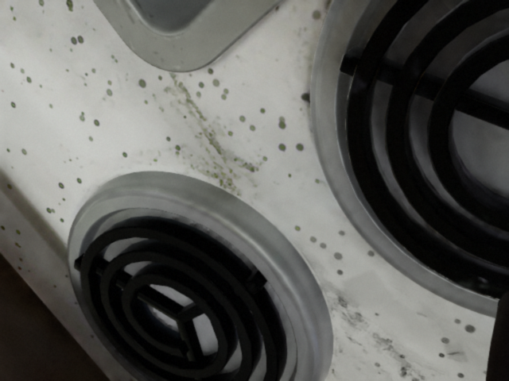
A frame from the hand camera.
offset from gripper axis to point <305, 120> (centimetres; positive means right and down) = 2.2, -0.3
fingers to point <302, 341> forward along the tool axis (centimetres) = 12.3
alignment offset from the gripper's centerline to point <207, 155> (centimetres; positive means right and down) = -1.3, 1.5
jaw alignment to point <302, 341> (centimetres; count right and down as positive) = 2.4, 8.7
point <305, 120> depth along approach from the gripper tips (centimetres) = 11.9
